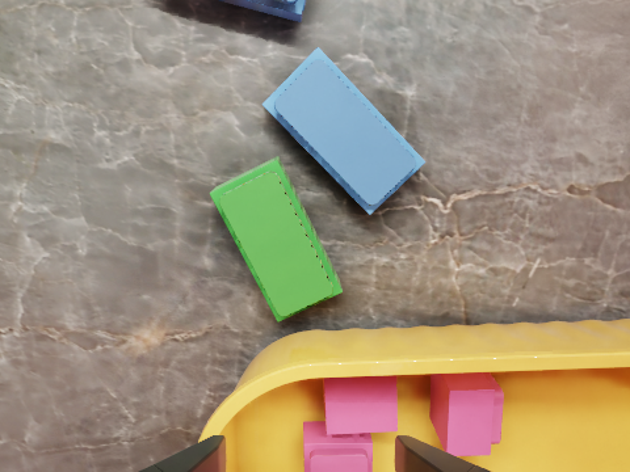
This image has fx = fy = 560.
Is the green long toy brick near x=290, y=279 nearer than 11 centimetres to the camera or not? no
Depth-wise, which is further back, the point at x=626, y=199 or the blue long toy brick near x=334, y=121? the point at x=626, y=199
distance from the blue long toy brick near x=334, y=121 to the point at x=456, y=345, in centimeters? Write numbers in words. ten centimetres
